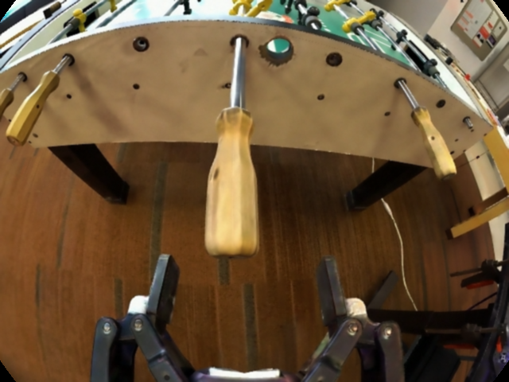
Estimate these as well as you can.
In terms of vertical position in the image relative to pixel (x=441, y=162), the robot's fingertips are further down.
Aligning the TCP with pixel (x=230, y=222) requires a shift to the left.
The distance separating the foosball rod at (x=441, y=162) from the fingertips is 29.2 cm.
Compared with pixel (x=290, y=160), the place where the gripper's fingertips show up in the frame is lower.
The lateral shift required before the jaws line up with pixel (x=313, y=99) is 11.5 cm to the right.
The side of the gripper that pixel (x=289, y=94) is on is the right.
